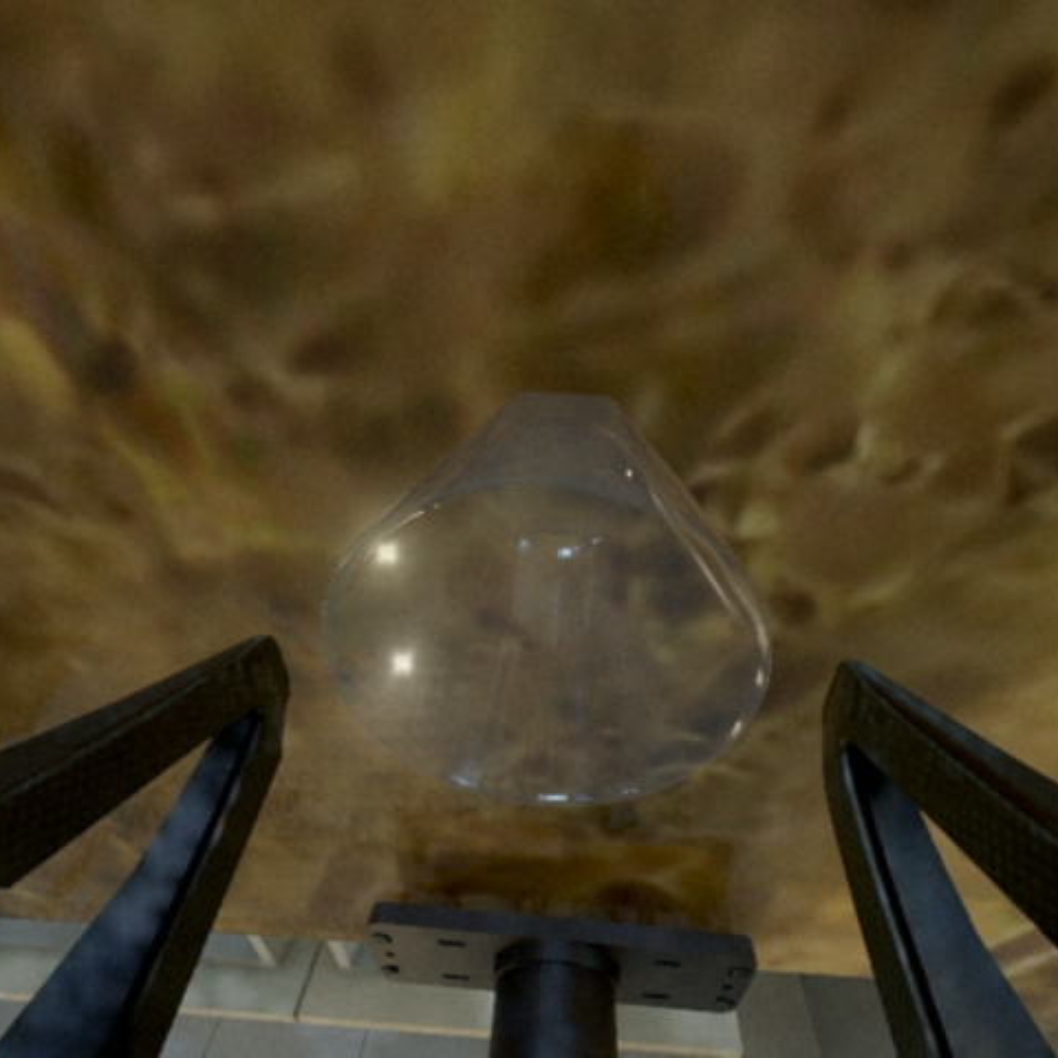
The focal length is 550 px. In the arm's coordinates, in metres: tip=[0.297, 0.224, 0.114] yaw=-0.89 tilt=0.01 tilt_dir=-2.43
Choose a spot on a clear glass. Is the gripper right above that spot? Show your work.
Clear glass: at (587, 547)
Where the gripper would land: (559, 483)
Offset right in the image ≈ 0.008 m
Offset up in the image ≈ -0.021 m
Image right, in the arm's axes = (cos(yaw), sin(yaw)) = (cos(-0.89), sin(-0.89)) = (0.629, -0.777)
Image up, in the arm's axes = (-sin(yaw), cos(yaw)) = (0.777, 0.629)
Move = offset right × image right + offset up × image up = 0.008 × (0.629, -0.777) + (-0.021) × (0.777, 0.629) = (-0.011, -0.019) m
New position = tip + move = (0.297, 0.224) + (-0.011, -0.019) = (0.286, 0.205) m
Length of the move = √((-0.011)² + (-0.019)²) = 0.022 m
Lined up (within 0.02 m)? 0.022 ≥ 0.02, so no
